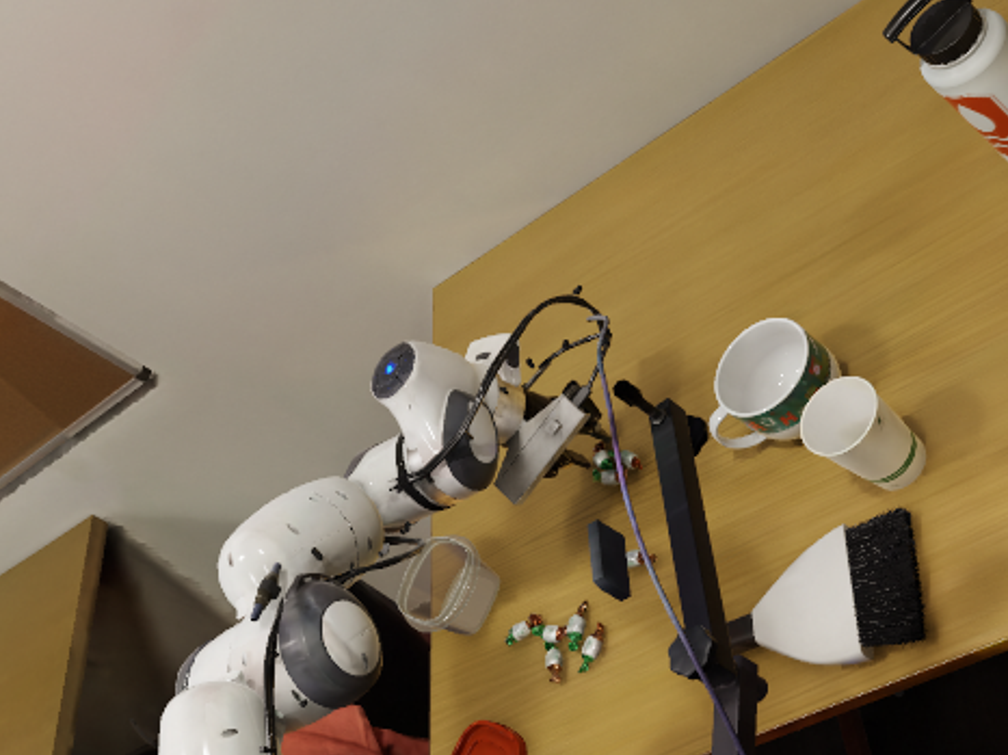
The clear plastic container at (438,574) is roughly 0.12 m across.
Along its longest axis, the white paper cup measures 0.13 m.
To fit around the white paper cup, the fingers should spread 0.07 m.
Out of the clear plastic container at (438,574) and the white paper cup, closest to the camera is the white paper cup.
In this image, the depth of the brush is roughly 1.63 m.
